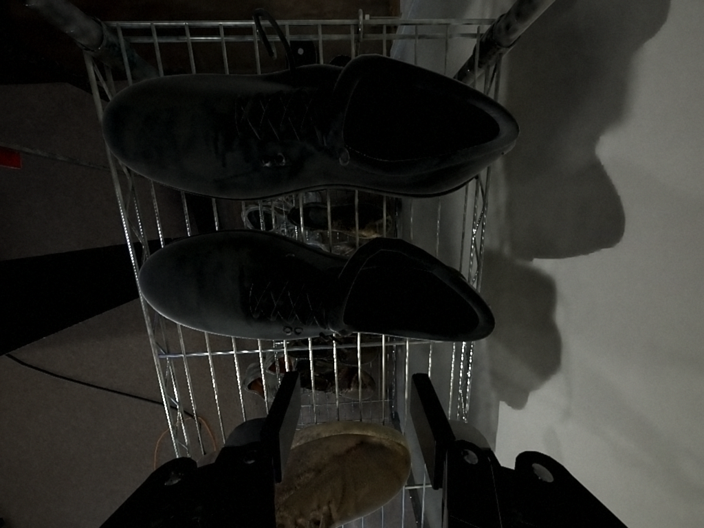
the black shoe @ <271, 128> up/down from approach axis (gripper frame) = up by 139 millimetres
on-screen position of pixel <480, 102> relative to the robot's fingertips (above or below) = above
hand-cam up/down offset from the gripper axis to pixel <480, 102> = up by 152 millimetres
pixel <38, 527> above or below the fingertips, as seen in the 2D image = below
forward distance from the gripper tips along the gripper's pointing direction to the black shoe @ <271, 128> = 63 millimetres
